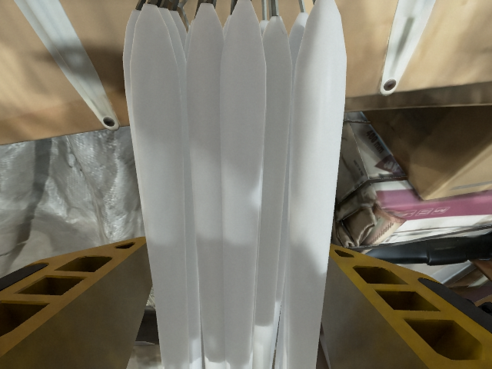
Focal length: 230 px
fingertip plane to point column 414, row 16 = 87 mm.
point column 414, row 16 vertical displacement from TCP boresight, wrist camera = 90 mm up.
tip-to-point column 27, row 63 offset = 131 mm left, 67 mm up, 86 mm forward.
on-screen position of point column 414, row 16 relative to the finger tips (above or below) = Above.
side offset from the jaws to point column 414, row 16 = 97 mm right.
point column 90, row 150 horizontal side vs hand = Left.
